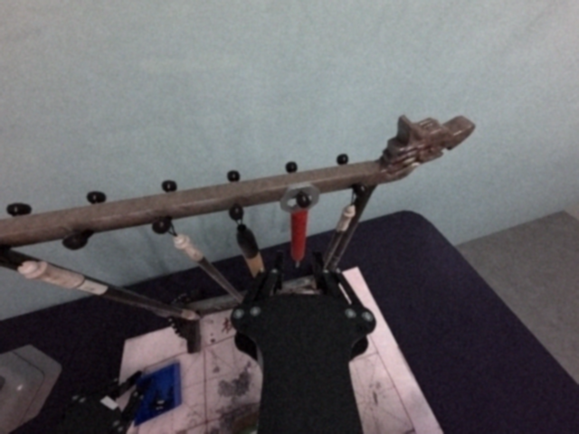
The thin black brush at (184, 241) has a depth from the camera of 12cm.
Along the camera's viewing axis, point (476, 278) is 43cm out.
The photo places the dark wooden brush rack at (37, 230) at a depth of 10cm.
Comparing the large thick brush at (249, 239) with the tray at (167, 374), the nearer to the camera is the large thick brush.
